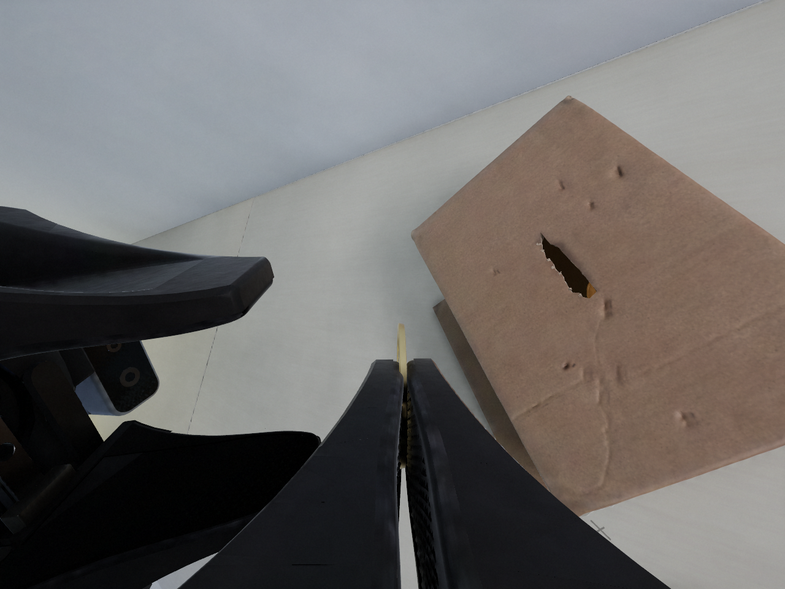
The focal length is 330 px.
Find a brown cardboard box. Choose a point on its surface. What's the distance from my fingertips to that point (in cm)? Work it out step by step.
Where the fingertips would meet: pixel (403, 392), depth ~ 8.0 cm
Brown cardboard box: pixel (682, 346), depth ~ 14.1 cm
Forward = object depth - fingertip depth = 14.1 - 8.0 = 6.1 cm
Right of the fingertips ~ 12.0 cm
Down from the fingertips ~ -0.2 cm
Total distance = sqrt(forward**2 + right**2 + down**2) = sqrt(6.1**2 + 12.0**2 + (-0.2)**2) = 13.5 cm
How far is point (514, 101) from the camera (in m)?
0.358
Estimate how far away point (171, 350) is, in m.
0.760
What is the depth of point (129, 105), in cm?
47.8
